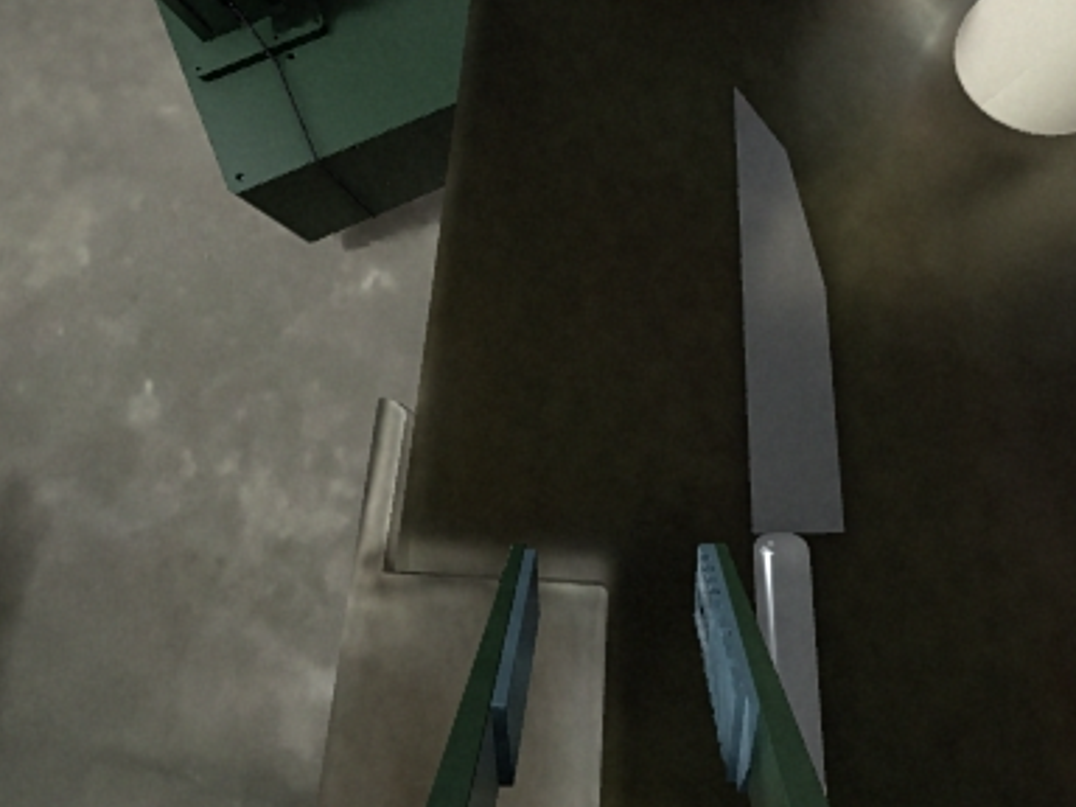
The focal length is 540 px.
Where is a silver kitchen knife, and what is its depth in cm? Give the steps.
Position in the image: (785, 494)
Edges: (748, 442), (837, 438)
Size in the image = √((837 - 748)² + (442 - 438)²) = 89 px
Real size ≈ 3.4 cm
Distance from the camera = focal length · real size / size in the image = 540 · 3.4 / 89 = 20.6 cm
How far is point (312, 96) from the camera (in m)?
0.75
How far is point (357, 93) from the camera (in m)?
0.76
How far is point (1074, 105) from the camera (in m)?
0.21
